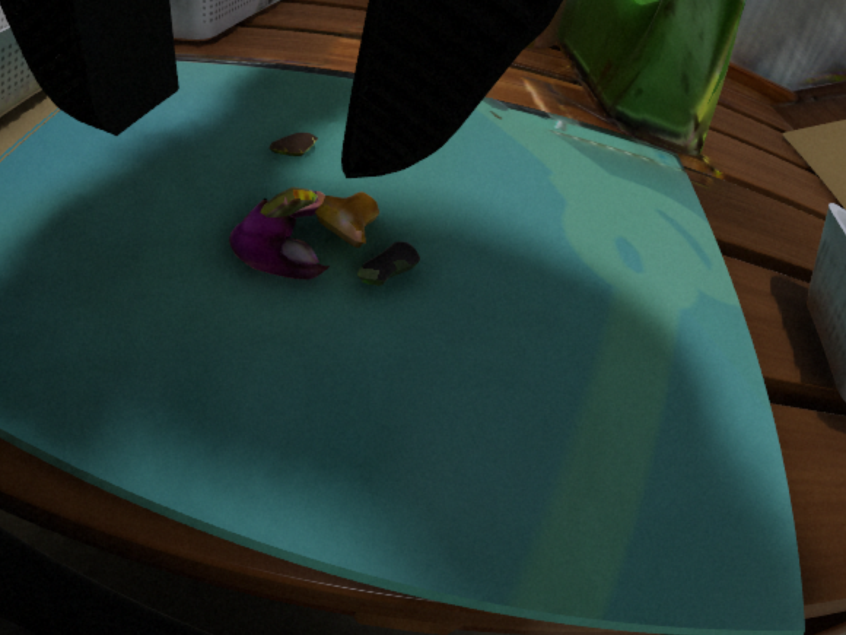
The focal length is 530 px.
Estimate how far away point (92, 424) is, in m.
0.101
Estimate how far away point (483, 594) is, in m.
0.087
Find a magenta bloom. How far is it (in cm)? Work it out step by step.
Location: (272, 237)
Opposite edges: (245, 216), (308, 278)
Size in pixels = √((308 - 245)² + (278 - 216)²) = 88 px
Physical size ≈ 2.4 cm
Distance = focal length × physical size / size in pixels = 530 × 2.4 / 88 = 14.5 cm
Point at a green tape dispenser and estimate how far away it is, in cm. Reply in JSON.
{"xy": [630, 69], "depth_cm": 23.6}
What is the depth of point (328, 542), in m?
0.092
